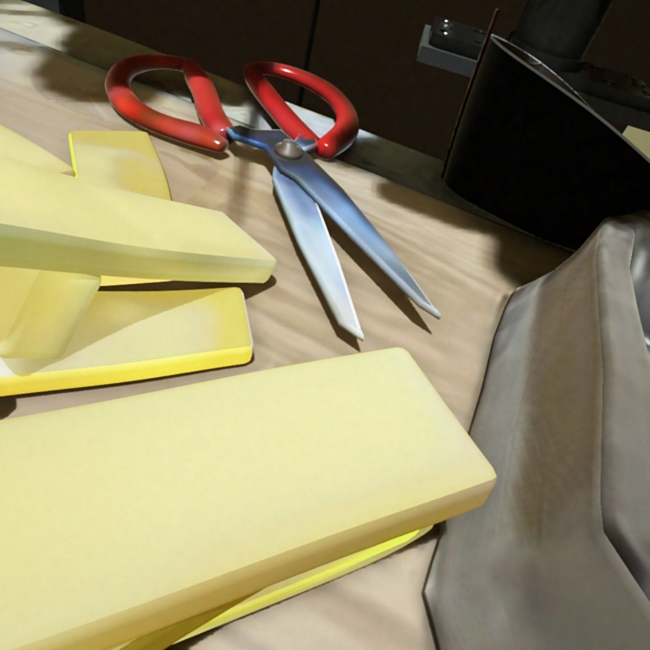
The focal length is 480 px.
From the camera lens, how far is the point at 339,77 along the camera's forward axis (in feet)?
3.881

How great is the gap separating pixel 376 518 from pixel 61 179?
10.1 cm

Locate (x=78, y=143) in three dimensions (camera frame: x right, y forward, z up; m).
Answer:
(-0.090, 0.177, 0.066)

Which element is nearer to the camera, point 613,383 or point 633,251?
point 613,383

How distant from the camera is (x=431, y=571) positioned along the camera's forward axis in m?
0.103

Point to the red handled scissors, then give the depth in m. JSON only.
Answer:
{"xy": [289, 179], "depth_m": 0.193}

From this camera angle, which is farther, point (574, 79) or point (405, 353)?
point (574, 79)

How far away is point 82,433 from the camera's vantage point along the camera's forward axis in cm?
7.0

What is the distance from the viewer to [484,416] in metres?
0.132

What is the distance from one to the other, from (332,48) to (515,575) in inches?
49.93

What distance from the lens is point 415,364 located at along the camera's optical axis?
3.73 inches

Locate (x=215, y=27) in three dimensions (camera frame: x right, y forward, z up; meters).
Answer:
(-0.264, 1.162, 0.718)

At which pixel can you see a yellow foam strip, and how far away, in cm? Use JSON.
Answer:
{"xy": [162, 230], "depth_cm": 12.2}

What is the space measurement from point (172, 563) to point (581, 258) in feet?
0.457

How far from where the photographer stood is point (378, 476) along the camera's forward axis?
7.5 centimetres

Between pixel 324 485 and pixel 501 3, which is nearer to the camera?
pixel 324 485

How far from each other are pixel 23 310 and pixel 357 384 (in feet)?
0.222

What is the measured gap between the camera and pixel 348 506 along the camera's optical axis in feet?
0.232

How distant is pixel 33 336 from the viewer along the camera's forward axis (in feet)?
0.330
